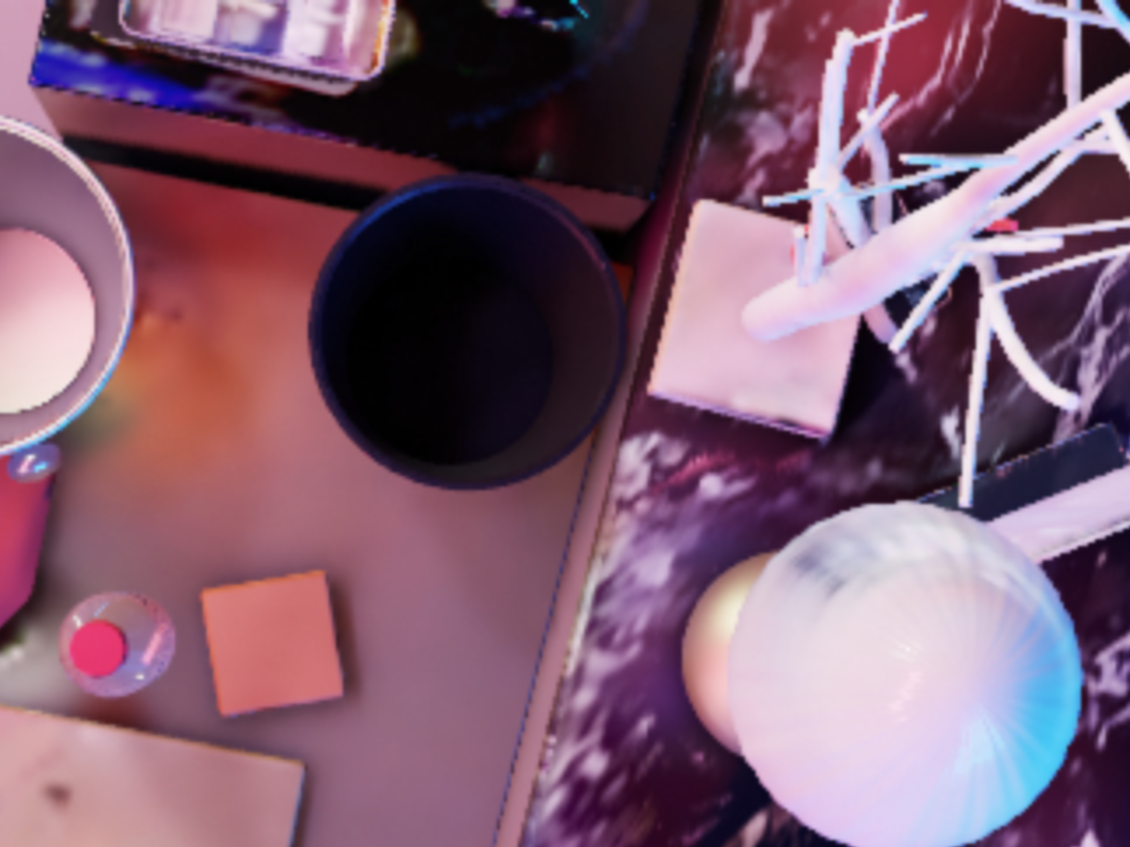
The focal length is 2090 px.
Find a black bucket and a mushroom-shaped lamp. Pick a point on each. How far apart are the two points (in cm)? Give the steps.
Black bucket: at (509, 302), depth ≈ 132.9 cm
Mushroom-shaped lamp: at (862, 645), depth ≈ 78.9 cm
Gap across the image ≈ 20.5 cm
Depth gap = 132.9 - 78.9 = 54.0 cm
Total distance = sqrt(gap across the image^2 + depth gap^2) = sqrt(20.5^2 + 54.0^2) = 57.8 cm
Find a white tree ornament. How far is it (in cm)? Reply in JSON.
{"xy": [778, 334], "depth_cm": 102.8}
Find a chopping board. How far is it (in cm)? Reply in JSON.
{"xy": [26, 827], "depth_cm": 130.3}
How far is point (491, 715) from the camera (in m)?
1.32
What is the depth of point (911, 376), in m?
1.09
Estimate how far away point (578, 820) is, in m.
1.08
